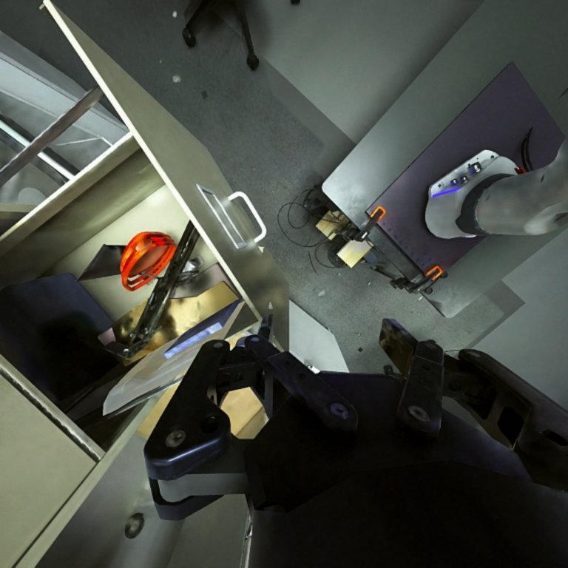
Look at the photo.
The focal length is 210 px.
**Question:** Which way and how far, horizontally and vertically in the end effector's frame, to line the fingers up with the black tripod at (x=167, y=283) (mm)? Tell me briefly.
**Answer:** Move the gripper 250mm left and 34mm down.

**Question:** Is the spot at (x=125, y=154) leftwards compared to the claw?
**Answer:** Yes

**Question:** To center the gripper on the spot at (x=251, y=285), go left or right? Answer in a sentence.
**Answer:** With respect to the fingers, the spot at (x=251, y=285) is located on the left.

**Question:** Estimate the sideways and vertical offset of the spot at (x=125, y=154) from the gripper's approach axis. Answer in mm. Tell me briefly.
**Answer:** Move the gripper 270mm left and 169mm up.

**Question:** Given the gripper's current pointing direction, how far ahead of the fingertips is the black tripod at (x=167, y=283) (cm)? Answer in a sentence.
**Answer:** The axial distance from the jaws to the black tripod at (x=167, y=283) is 20.5cm.

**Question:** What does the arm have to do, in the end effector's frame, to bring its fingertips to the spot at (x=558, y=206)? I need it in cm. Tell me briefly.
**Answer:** It's 34.7cm right, 9.5cm up and 16.2cm forward.

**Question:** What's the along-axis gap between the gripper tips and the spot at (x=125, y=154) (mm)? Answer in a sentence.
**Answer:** Counting only the direction the gripper points, the spot at (x=125, y=154) is ahead of the jaw tips by 189mm.

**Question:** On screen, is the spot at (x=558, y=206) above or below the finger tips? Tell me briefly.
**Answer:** In the picture, the spot at (x=558, y=206) is above the finger tips.

